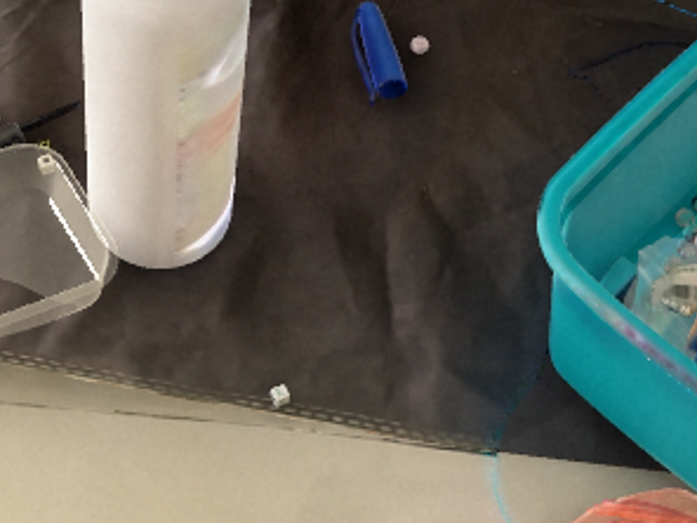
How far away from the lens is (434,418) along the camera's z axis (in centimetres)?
57.5

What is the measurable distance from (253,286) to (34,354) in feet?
0.254

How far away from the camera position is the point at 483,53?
66.5 cm

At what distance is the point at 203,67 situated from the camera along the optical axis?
506mm

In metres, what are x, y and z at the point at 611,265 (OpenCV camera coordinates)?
(0.089, 0.001, 0.602)

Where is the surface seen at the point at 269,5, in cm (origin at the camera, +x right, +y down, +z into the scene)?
(-3.0, -9.7, 66.7)

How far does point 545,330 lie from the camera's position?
1.959ft

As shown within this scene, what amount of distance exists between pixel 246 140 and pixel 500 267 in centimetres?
10.2

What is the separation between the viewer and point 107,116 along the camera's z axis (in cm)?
53.0

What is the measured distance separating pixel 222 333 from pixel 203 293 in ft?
0.056

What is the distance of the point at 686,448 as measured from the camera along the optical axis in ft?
1.796

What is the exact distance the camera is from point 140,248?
579 millimetres

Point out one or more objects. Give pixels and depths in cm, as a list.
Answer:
- tall white bottle (149, 36): 49.1 cm
- small clear tub (20, 203): 60.2 cm

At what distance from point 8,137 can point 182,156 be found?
0.095 meters

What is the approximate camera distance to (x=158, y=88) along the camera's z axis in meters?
0.509
